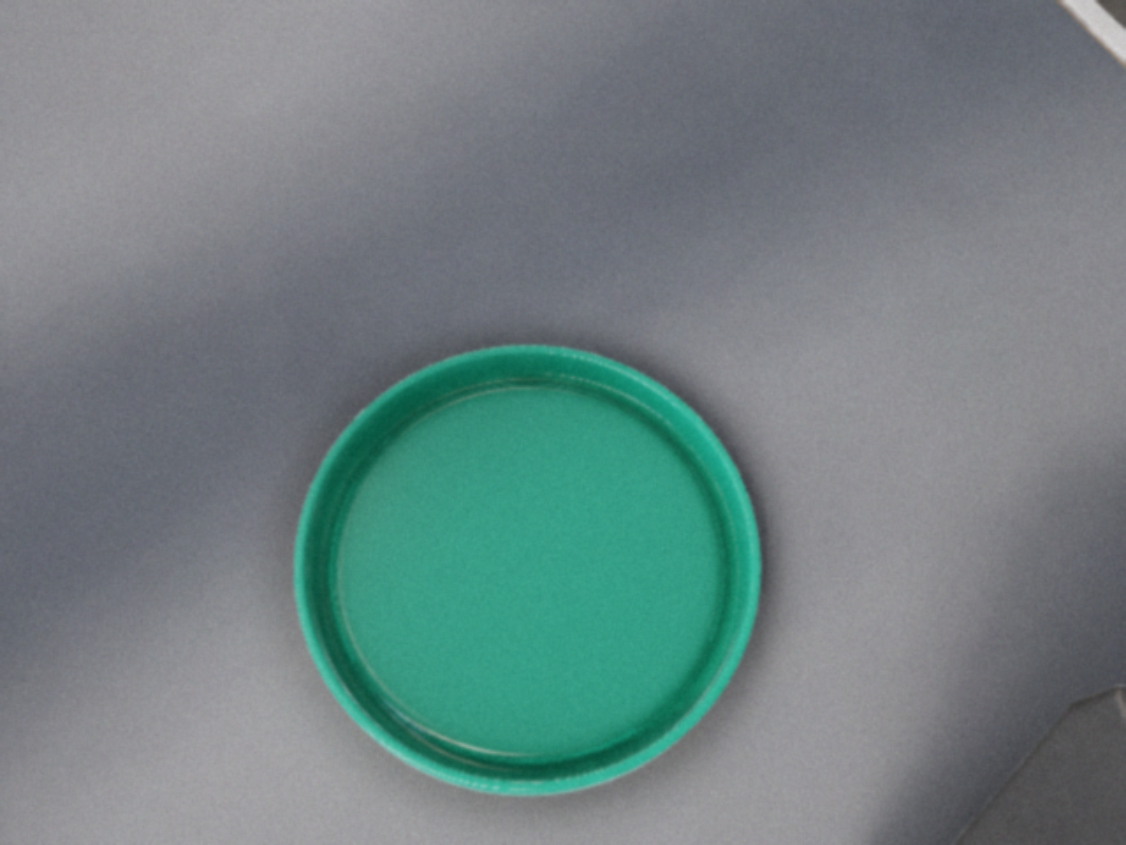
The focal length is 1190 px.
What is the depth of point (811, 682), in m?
0.233
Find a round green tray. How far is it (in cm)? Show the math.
Position in the image: (562, 615)
Opposite edges: (365, 730), (689, 406)
Span in pixels = sqrt((689 - 365)^2 + (730 - 406)^2) = 458 px
Actual span: about 9.2 cm
Distance = focal length * actual span / span in pixels = 1190 * 9.2 / 458 = 23.9 cm
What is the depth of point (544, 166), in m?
0.282
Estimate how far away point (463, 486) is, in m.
0.244
